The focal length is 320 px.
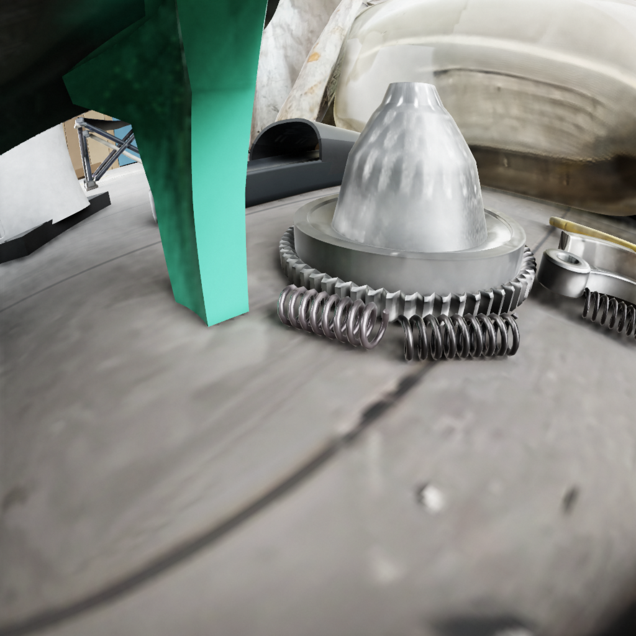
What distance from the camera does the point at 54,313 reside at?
0.114m

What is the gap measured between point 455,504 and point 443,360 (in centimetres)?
4.1

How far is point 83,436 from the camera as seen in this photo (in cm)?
6.1

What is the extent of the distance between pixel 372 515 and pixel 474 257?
76 millimetres

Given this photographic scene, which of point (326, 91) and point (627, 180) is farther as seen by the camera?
point (326, 91)

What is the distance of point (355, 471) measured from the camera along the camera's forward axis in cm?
5.7

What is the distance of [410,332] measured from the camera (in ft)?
0.251

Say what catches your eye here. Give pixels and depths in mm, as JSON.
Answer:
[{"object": "loose spring", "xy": [335, 322], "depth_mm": 84}]

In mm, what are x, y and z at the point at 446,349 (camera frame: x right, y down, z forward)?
(35, 9, 83)

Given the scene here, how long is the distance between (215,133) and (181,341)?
0.200 feet

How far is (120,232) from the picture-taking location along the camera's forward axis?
0.708 feet

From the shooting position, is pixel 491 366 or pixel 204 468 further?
pixel 491 366

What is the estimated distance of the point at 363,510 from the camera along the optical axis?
0.050 meters

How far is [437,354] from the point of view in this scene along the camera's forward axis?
0.077 m

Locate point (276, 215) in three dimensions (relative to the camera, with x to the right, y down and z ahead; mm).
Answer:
(-28, -69, 209)

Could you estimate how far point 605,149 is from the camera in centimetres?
18.7

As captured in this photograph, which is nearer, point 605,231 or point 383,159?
point 383,159

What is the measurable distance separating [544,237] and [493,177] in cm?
15.5
